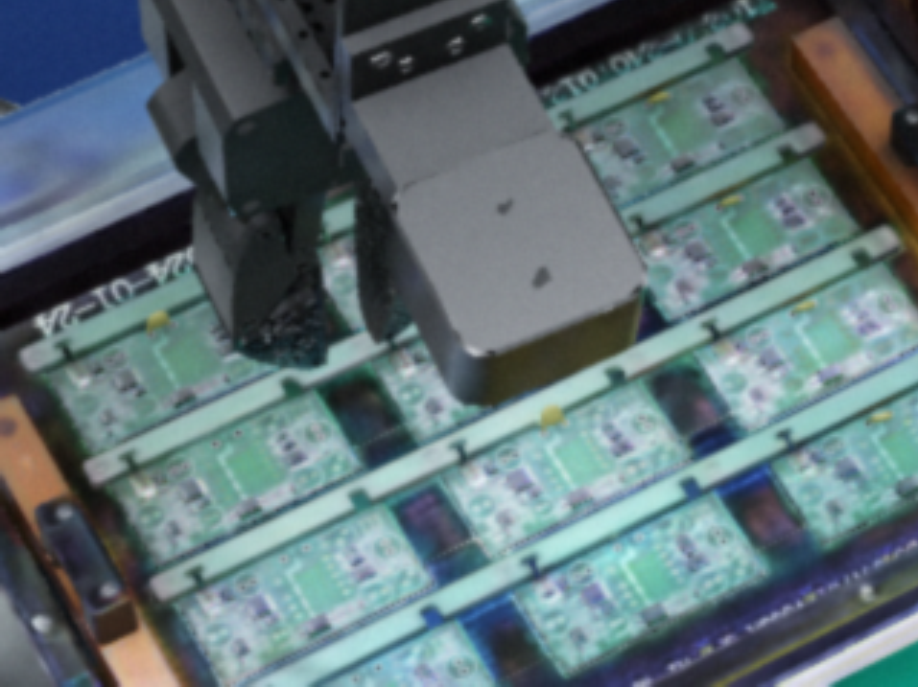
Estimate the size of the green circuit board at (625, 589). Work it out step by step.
Actual size ≈ 6.6 cm
Edges: (538, 634), (739, 532)
Size in the image = √((739 - 538)² + (634 - 532)²) = 225 px
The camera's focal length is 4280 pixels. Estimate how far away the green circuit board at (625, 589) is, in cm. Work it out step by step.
Depth = focal length × actual size / size in the image = 4280 × 6.6 / 225 = 125.5 cm
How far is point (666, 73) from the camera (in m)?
1.347
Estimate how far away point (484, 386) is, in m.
0.941
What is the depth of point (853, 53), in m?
1.340
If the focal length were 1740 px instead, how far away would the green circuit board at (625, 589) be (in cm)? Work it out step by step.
Depth = focal length × actual size / size in the image = 1740 × 6.6 / 225 = 51.0 cm
